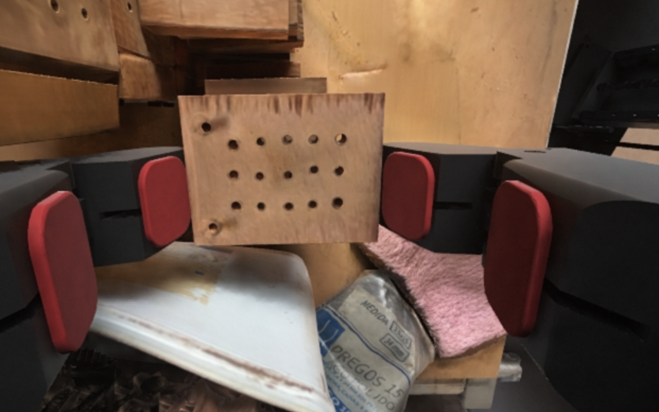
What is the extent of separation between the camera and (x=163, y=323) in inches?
5.09

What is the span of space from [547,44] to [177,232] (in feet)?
1.022

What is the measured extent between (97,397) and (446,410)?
1.607 ft

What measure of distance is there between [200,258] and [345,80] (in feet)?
0.582

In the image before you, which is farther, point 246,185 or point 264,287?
point 264,287

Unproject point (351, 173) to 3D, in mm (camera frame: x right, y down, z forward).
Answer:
(9, -15, 152)

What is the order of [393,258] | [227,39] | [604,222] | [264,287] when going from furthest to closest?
[393,258] > [264,287] > [227,39] > [604,222]

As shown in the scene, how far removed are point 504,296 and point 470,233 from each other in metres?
0.047

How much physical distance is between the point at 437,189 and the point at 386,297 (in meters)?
0.195

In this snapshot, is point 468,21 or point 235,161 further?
point 468,21

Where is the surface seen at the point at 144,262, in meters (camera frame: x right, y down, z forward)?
(-0.108, 0.033, 0.185)

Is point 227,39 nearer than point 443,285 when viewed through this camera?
Yes

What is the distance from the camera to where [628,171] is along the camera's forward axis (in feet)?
0.259

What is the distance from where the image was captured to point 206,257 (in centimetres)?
21.8

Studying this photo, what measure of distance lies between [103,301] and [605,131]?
81.8cm

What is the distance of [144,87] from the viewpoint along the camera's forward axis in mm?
152

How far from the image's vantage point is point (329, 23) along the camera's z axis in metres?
0.259

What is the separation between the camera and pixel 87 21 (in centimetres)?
10.8

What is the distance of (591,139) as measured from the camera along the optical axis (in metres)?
0.765

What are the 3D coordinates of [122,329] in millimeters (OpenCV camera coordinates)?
(-77, 46, 118)

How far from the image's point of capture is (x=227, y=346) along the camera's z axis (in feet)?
0.452

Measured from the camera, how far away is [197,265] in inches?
7.87

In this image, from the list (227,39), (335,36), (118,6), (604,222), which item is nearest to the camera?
(604,222)
